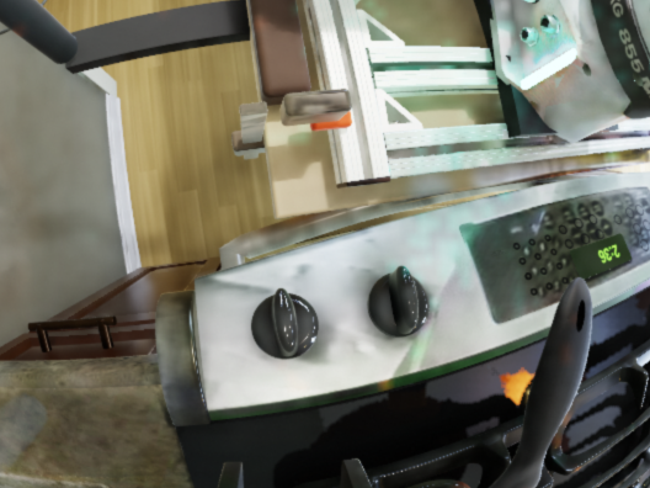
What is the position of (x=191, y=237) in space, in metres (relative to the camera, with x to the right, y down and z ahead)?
(-0.400, -0.018, 1.093)

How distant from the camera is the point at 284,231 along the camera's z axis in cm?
41.9

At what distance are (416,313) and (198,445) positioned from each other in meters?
0.175

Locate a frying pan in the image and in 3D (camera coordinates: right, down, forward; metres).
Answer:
(568, 340), at (0.118, 0.048, 0.155)

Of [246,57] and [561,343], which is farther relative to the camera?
[246,57]

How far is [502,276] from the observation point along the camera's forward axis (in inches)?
11.41

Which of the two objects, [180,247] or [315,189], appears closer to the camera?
[315,189]

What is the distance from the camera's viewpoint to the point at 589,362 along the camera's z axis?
0.299 m

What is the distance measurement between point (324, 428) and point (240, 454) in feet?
0.204

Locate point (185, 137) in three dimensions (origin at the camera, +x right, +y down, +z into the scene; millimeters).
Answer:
(-418, -320, 1058)

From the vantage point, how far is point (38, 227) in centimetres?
53.7

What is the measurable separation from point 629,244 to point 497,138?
0.193 metres

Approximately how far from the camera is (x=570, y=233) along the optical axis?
31.5 cm

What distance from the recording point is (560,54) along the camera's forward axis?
24.5cm

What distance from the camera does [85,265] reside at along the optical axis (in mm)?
721

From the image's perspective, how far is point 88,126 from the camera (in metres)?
0.795

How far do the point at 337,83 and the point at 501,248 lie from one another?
0.633 feet

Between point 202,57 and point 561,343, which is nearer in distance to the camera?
point 561,343

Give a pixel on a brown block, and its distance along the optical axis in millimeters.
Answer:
(276, 47), 276 millimeters

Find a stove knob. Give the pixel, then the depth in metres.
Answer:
(292, 314), 0.234 metres
